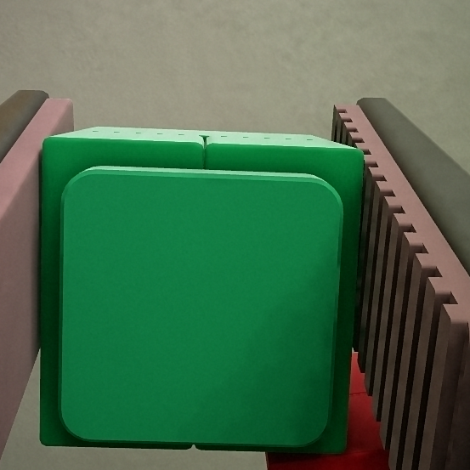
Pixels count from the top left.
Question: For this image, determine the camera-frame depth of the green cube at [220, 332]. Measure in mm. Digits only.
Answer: 81

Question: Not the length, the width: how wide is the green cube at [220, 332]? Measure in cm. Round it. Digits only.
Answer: 3

